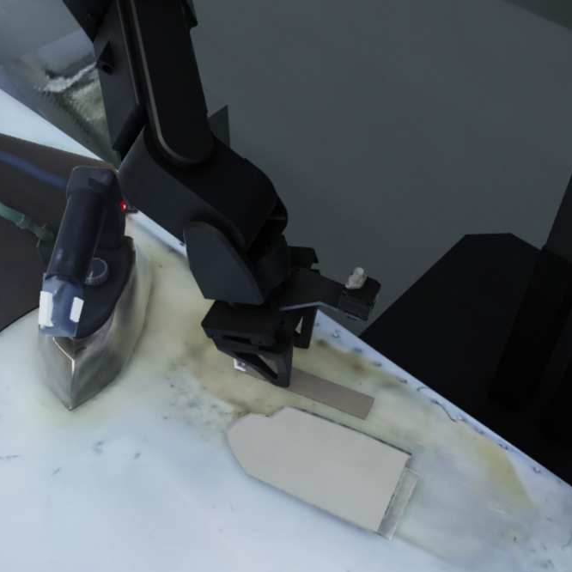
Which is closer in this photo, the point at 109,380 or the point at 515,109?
the point at 109,380

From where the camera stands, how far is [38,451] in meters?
0.70

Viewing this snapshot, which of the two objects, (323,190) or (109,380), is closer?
(109,380)

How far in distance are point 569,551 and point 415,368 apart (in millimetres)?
712

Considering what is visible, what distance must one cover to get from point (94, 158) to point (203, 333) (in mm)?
289

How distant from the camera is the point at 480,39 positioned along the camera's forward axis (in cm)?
243.6

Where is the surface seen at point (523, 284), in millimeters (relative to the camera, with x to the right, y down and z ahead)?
(431, -2, 1479)

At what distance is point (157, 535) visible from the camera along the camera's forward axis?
25.78 inches

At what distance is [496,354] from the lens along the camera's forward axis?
1377mm

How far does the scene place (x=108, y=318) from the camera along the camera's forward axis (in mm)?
747

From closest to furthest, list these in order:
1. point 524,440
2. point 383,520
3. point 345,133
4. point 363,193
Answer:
point 383,520 < point 524,440 < point 363,193 < point 345,133

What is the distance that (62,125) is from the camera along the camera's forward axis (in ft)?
4.80

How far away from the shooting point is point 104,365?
29.05 inches

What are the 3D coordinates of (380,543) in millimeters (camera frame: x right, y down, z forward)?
(76, 207, 653)

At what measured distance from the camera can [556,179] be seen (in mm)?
2041

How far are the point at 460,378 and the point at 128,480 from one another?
30.79 inches

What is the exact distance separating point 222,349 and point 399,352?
29.02 inches

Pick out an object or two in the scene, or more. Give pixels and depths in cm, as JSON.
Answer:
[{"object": "clothes iron", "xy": [79, 261], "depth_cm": 68.5}, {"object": "flat brown strip", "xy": [313, 387], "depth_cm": 74.5}, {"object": "beige cardboard template", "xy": [340, 478], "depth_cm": 68.3}]
